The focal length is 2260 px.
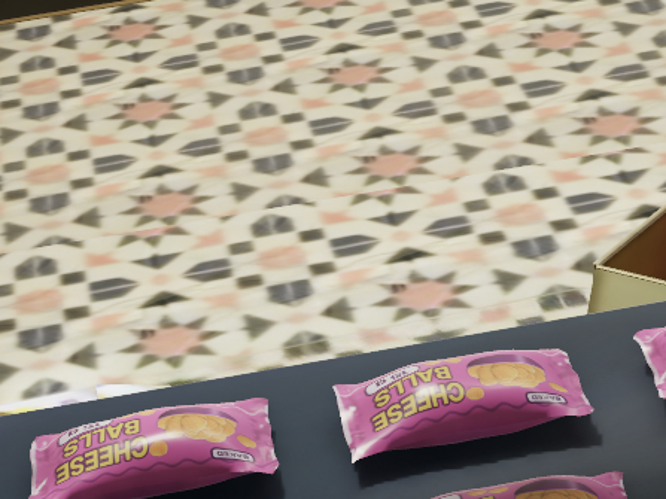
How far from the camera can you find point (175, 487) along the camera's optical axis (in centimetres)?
119.6

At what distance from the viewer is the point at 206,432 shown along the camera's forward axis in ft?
3.946

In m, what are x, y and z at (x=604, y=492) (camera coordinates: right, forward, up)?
(0.136, 1.127, -0.121)

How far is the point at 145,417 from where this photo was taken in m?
1.219

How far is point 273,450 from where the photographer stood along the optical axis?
47.57 inches

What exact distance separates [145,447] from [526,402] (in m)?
0.204

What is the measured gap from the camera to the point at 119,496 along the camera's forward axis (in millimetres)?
1195

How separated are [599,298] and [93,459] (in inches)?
26.94

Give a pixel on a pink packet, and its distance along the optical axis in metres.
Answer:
(201, 447), 1.195 metres

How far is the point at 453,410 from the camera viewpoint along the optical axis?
1200 millimetres

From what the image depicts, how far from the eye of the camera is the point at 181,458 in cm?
119.2

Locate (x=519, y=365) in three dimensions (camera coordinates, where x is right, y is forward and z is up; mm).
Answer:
(101, 1228, -63)

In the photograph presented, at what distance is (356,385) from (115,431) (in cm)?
13.8

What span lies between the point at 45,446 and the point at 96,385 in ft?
3.779

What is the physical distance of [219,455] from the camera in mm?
1194
